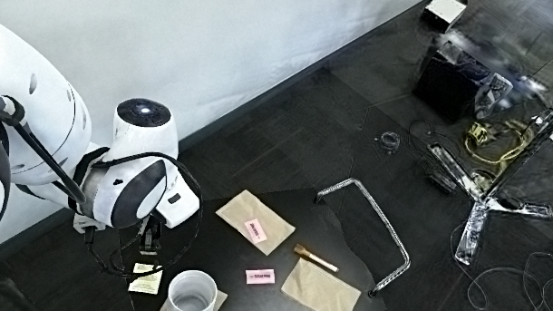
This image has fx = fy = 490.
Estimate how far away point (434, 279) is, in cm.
249.7
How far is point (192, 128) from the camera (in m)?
2.401
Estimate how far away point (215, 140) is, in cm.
257.7
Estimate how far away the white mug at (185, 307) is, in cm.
93.6
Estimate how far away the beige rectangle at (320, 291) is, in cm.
112.3
